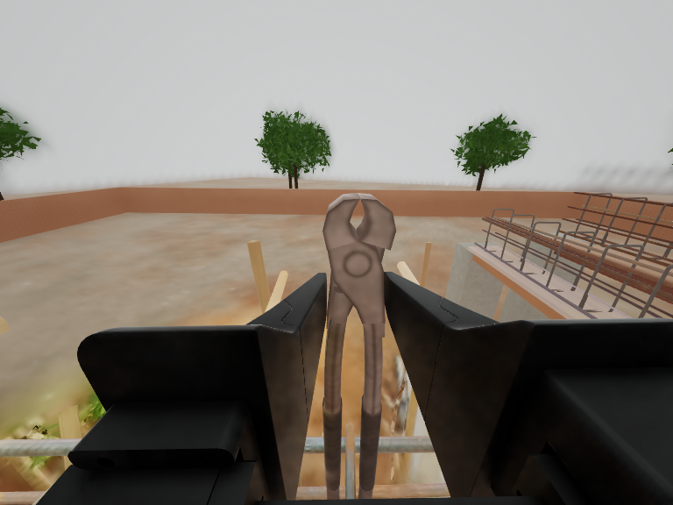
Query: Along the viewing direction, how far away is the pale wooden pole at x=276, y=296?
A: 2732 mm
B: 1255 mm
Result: B
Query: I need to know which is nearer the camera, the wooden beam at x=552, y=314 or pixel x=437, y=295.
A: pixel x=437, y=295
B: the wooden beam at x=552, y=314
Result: A
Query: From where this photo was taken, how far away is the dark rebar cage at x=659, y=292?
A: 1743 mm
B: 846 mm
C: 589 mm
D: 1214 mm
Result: C
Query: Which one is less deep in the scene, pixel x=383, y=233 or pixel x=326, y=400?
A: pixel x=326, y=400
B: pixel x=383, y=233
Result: B
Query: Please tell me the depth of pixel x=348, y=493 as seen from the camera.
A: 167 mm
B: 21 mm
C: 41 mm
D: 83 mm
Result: A
